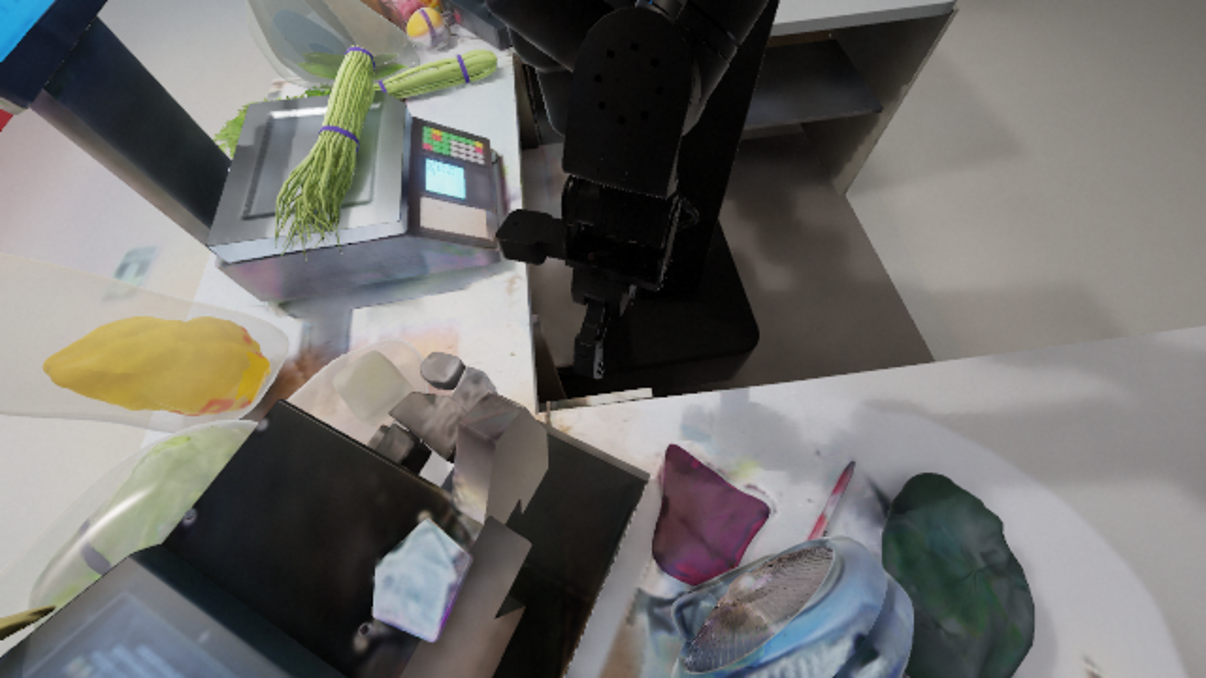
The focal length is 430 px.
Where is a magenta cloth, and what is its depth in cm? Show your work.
Pixel: (705, 513)
Endpoints: (661, 569), (721, 478)
Size in the image = √((721 - 661)² + (569 - 478)²) = 109 px
Actual size ≈ 15.0 cm
Depth = focal length · actual size / size in the image = 430 · 15.0 / 109 = 59.2 cm
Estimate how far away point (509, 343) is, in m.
0.74
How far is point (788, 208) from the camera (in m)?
1.82
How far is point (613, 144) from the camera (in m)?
0.27
